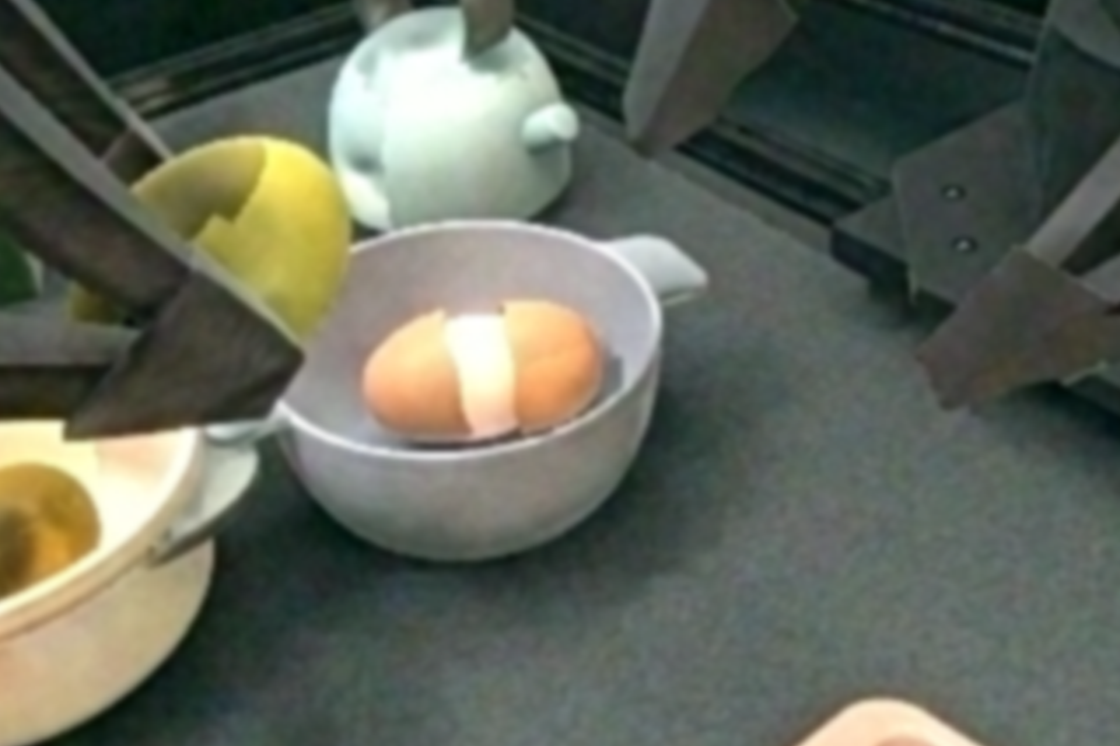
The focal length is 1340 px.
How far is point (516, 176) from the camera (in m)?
0.531
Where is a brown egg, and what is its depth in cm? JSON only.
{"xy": [421, 358], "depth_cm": 40.5}
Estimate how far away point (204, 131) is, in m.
0.640
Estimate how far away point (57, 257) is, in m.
0.154
